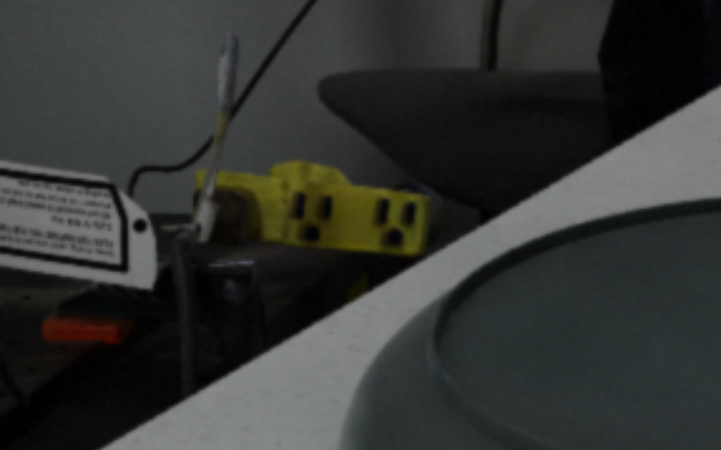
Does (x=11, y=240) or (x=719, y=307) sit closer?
(x=719, y=307)

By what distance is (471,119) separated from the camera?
224.4cm

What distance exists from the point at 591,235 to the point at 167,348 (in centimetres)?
30.1

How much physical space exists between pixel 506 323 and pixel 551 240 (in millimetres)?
60

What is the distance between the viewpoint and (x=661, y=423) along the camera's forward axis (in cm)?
40.1

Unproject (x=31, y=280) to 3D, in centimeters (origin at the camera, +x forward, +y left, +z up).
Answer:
(88.6, 16.0, -2.7)

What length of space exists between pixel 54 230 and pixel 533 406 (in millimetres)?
380

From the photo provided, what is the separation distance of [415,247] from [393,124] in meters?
1.431

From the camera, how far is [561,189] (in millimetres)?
676

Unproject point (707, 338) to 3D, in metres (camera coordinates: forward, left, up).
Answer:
(0.445, -0.087, -0.028)

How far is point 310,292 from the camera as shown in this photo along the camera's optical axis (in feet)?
2.764

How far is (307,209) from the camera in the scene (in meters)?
0.845

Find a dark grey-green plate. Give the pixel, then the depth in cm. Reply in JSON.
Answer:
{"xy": [574, 426], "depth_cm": 40.4}

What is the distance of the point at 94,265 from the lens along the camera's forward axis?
0.752 metres

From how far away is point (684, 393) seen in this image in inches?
16.33

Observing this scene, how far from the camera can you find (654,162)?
699 mm

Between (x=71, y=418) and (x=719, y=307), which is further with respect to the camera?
(x=71, y=418)
